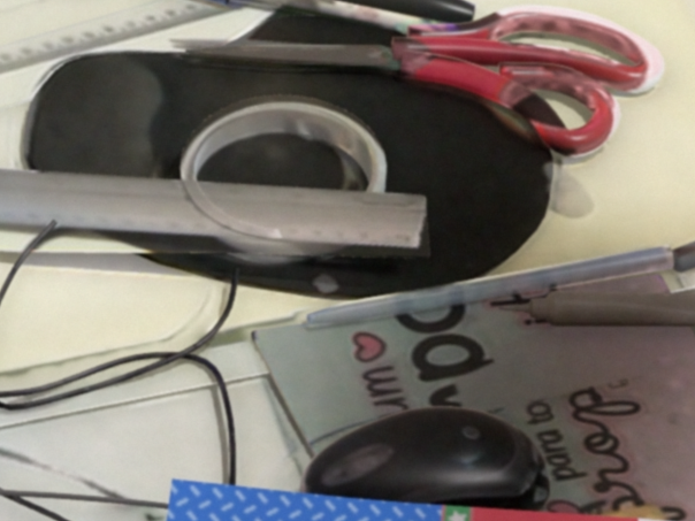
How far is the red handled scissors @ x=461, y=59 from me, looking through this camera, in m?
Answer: 2.08 m
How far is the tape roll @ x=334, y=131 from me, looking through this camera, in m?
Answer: 2.04 m
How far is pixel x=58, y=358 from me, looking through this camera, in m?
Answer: 1.96 m
